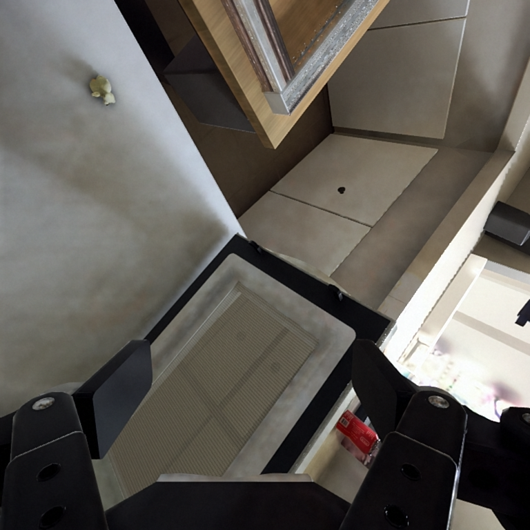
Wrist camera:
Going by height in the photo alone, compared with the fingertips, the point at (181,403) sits lower.
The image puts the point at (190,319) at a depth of 16.7 inches.
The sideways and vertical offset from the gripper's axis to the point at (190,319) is 4.4 inches to the left and 3.7 inches down.
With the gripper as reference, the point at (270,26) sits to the right.
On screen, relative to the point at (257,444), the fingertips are higher.
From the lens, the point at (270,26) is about 13.5 inches away.
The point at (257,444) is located 8.9 inches from the end effector's fingertips.
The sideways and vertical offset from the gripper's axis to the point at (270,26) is 0.5 inches to the right and 11.8 inches up.
